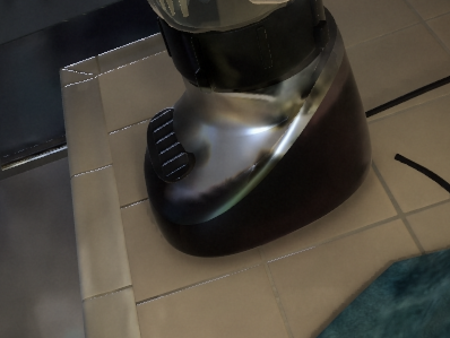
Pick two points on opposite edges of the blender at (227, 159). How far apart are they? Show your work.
True size ≈ 18.0 cm
Endpoints: (148, 198), (359, 94)
Size in pixels = √((359 − 148)² + (198 − 94)²) = 235 px
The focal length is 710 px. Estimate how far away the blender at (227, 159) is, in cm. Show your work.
Distance from the camera = focal length × true size / size in pixels = 710 × 18.0 / 235 = 54.4 cm
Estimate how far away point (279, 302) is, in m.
0.527
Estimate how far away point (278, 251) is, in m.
0.558
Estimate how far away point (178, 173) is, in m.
0.538
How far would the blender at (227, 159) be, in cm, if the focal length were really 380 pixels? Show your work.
Distance from the camera = focal length × true size / size in pixels = 380 × 18.0 / 235 = 29.1 cm
